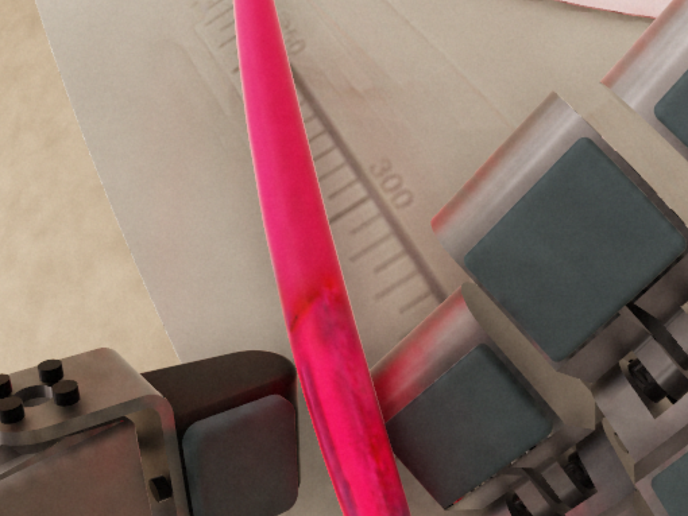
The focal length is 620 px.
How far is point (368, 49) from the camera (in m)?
0.143
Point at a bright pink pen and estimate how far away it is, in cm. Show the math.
Location: (316, 294)
Endpoints: (274, 272), (337, 255)
Apparent size = sqrt((337 - 274)**2 + (272 - 255)**2) = 65 px
Real size ~ 1.0 cm
Depth = focal length * real size / apparent size = 620 * 1.0 / 65 = 9.5 cm
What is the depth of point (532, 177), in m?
0.073
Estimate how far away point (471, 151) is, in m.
0.133
